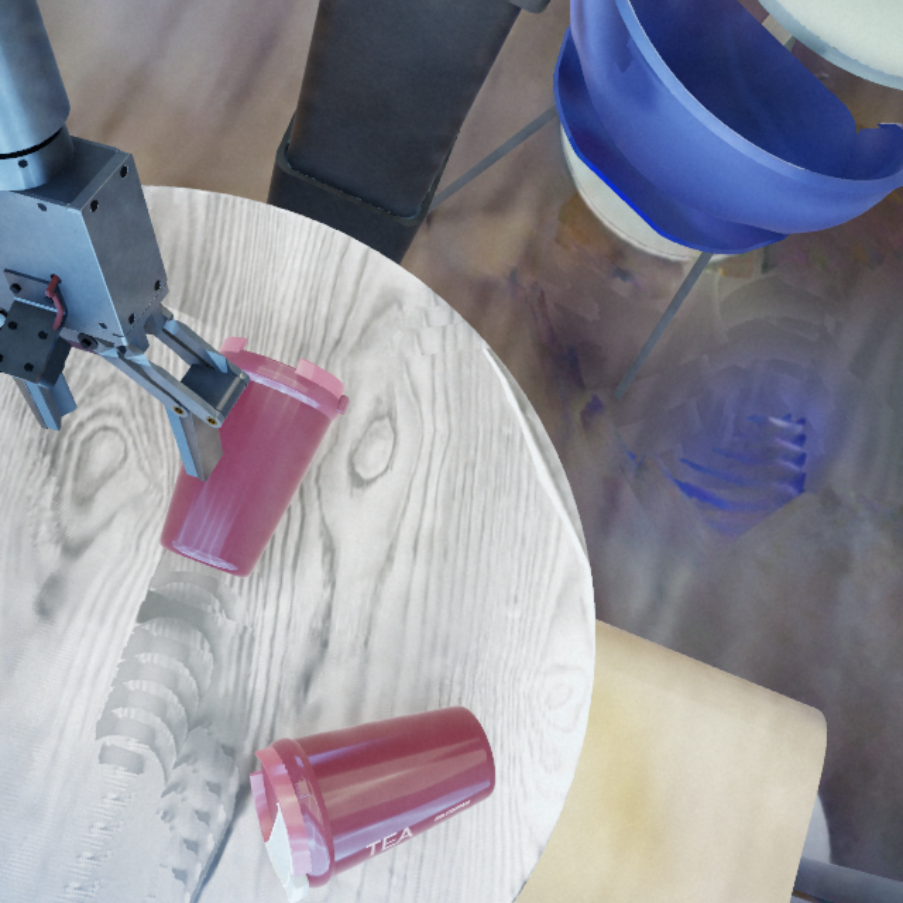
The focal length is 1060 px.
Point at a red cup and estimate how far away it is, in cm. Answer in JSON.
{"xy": [377, 795], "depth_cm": 61.2}
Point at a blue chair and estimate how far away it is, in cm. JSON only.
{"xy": [720, 95], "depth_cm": 168.5}
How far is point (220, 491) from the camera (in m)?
0.635
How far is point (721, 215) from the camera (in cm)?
145.8
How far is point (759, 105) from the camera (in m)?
1.697
